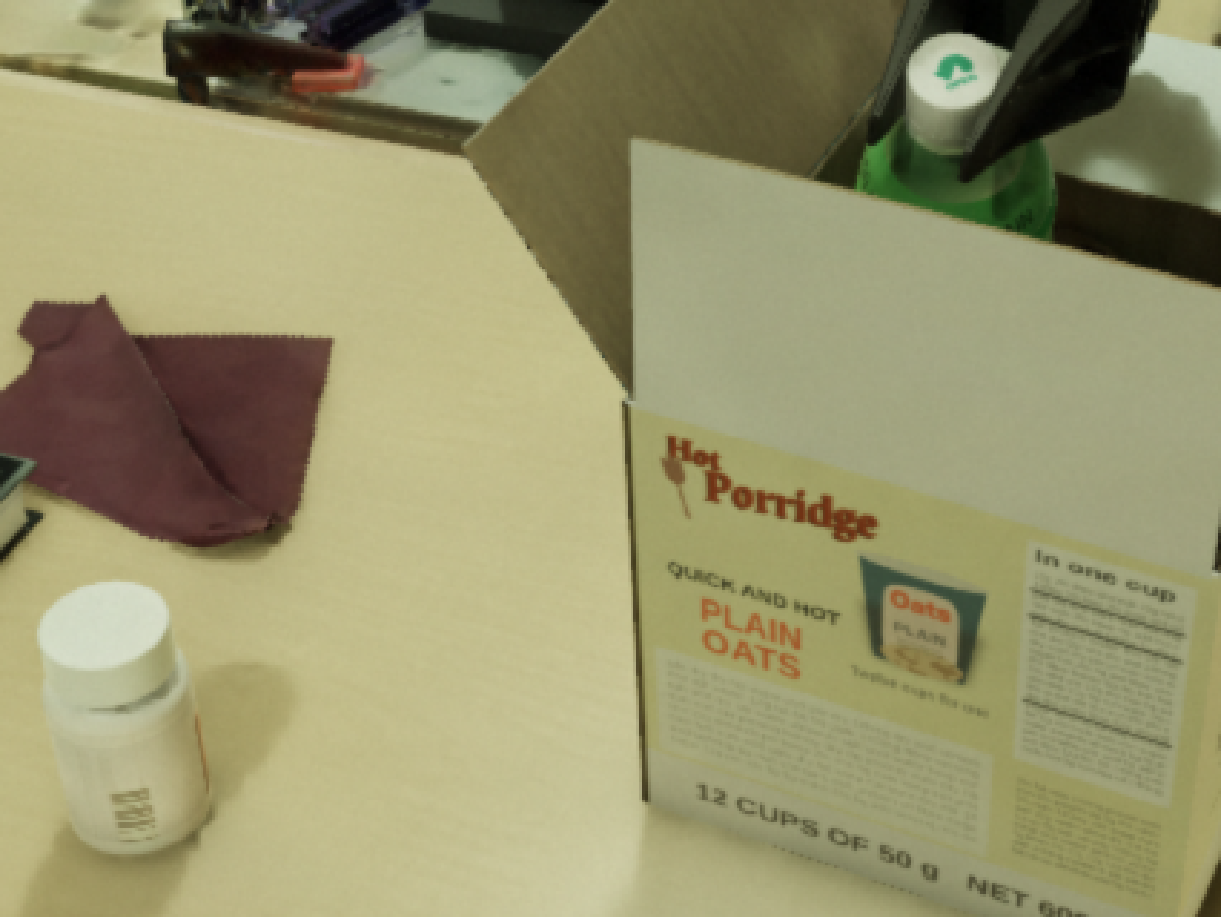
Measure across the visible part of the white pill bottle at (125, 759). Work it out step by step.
Physical size ≈ 4.9 cm
Endpoints: (60, 775), (203, 741)
Size in the image = √((203 - 60)² + (775 - 741)²) = 147 px
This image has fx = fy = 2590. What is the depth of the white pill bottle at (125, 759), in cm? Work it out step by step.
Depth = focal length × physical size / size in the image = 2590 × 4.9 / 147 = 86.3 cm
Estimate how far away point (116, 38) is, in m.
1.45
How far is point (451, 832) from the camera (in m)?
0.93
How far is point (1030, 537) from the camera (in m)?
0.79
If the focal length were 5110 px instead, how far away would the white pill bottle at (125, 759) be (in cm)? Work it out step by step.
Depth = focal length × physical size / size in the image = 5110 × 4.9 / 147 = 170.3 cm
